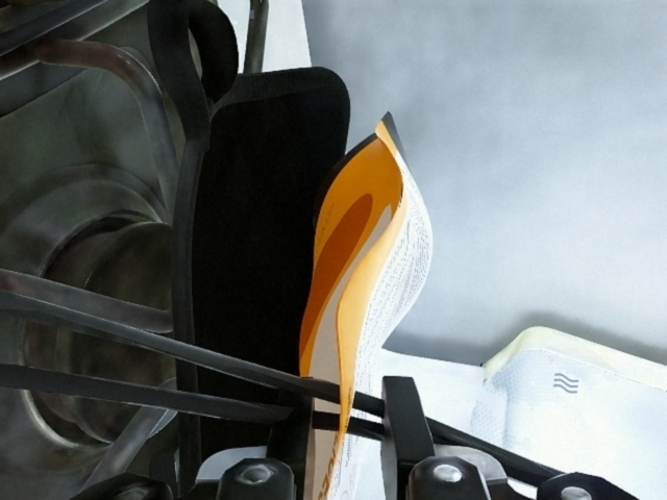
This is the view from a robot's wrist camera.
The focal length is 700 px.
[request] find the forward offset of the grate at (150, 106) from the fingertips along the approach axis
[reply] Close to 6 centimeters.
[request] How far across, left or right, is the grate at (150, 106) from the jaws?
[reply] Roughly 6 centimeters left.
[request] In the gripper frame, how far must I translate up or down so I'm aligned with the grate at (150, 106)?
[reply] It's 7 centimeters up.
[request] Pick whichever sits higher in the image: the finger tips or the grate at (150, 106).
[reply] The grate at (150, 106) is higher in the image.
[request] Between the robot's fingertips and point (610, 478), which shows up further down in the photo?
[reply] Point (610, 478) is further down in the photo.
